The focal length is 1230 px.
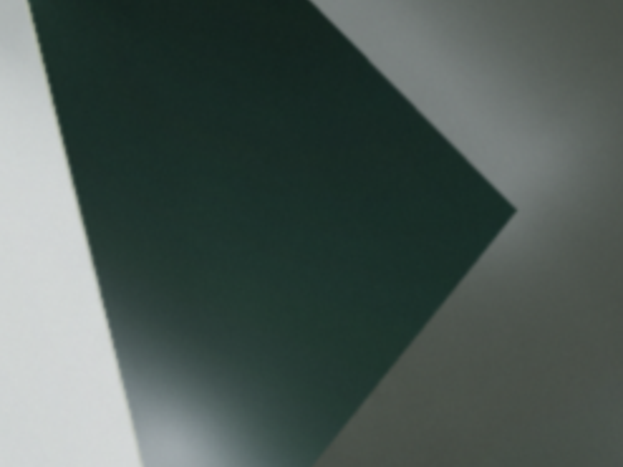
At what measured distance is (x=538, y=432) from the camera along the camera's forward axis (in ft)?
3.703

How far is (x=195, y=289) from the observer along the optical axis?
229 mm

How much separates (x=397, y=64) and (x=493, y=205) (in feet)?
2.956

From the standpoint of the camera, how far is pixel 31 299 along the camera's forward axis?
15.5 cm

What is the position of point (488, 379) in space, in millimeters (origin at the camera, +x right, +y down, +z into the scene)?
(149, 127, 1119)

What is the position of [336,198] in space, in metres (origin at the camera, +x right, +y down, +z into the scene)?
(0.004, -0.007, 0.244)

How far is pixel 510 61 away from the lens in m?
1.195

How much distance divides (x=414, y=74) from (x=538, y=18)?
5.71 inches

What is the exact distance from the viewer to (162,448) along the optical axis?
0.220 metres

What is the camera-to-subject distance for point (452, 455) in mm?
1091

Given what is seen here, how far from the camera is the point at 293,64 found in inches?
9.70

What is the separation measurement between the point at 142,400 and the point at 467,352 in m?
0.914

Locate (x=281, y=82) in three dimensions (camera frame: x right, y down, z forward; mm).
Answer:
(-6, -30, 244)

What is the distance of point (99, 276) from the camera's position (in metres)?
0.222

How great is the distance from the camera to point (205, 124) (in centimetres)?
23.6
